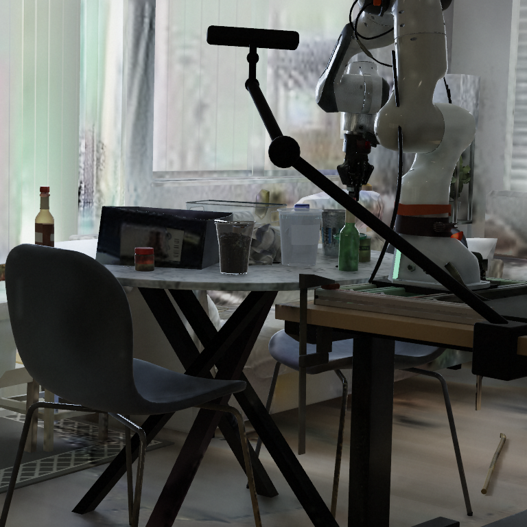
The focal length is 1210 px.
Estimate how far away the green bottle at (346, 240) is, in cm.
296.4
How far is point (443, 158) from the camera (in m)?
2.58
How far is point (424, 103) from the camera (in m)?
2.52
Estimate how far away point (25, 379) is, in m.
3.91
